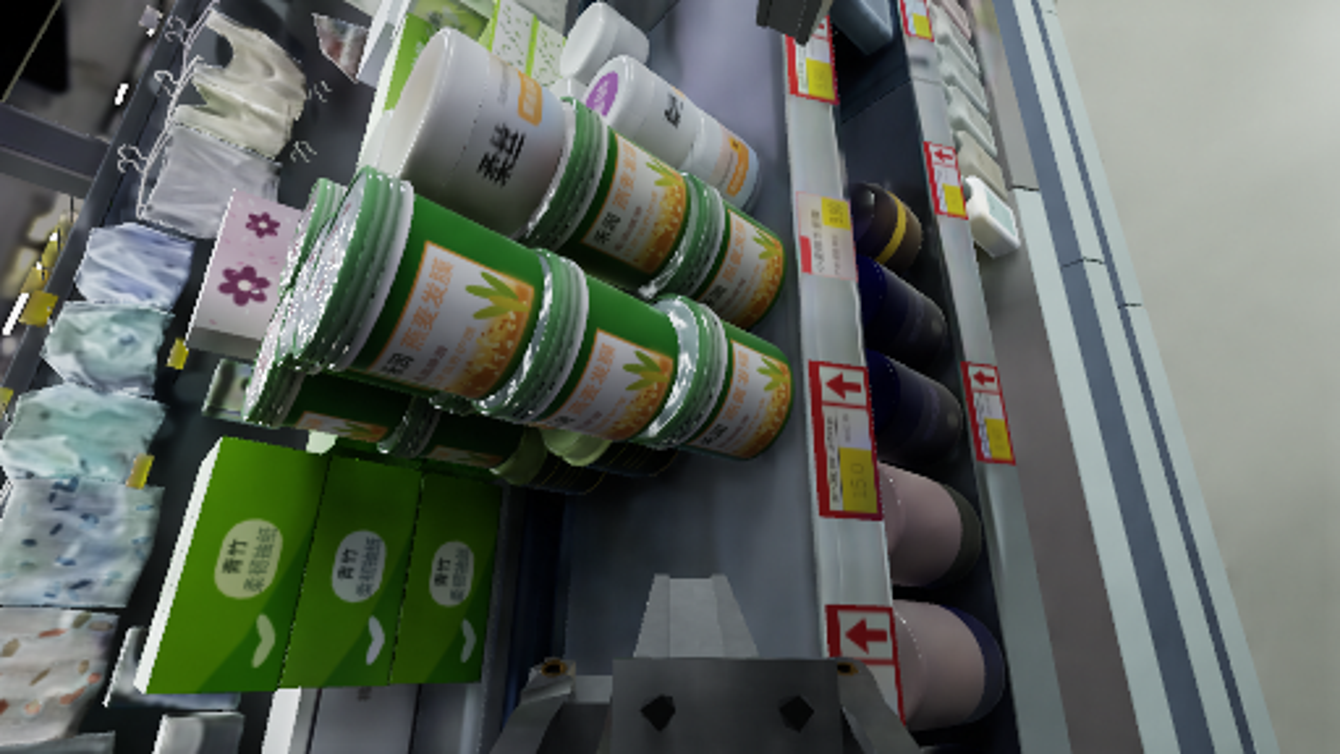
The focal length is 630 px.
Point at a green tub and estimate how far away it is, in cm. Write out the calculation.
Location: (616, 354)
Opposite edges: (591, 436), (639, 301)
Apparent size = √((639 - 591)² + (436 - 301)²) = 143 px
Real size ≈ 8.4 cm
Depth = focal length · real size / apparent size = 630 · 8.4 / 143 = 37.0 cm
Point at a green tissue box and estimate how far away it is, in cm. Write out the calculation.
Location: (268, 490)
Opposite edges: (173, 559), (300, 588)
Apparent size = √((300 - 173)² + (588 - 559)²) = 130 px
Real size ≈ 10.0 cm
Depth = focal length · real size / apparent size = 630 · 10.0 / 130 = 48.5 cm
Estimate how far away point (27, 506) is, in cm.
139.5
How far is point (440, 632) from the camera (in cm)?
57.5
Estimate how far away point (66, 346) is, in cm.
151.8
